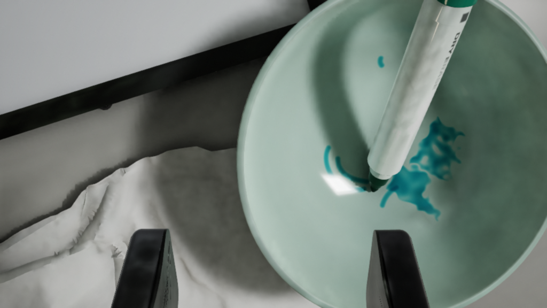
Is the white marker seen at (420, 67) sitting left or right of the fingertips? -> right
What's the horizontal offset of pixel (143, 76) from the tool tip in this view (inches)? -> 2.4 inches to the left
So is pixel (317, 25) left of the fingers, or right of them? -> right
